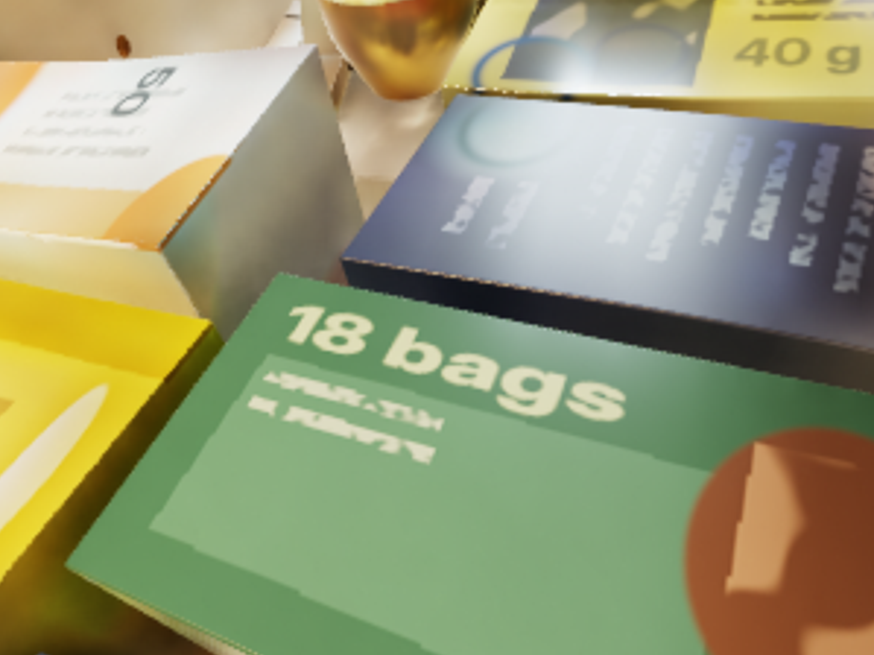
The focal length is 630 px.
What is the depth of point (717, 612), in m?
0.082
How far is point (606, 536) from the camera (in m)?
0.090
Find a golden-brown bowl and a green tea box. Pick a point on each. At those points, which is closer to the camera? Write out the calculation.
Golden-brown bowl: pixel (396, 48), depth ≈ 25.5 cm
Green tea box: pixel (521, 600), depth ≈ 8.6 cm
Compare the depths: 8.6 < 25.5
Closer to the camera: green tea box
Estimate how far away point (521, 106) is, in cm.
15.3
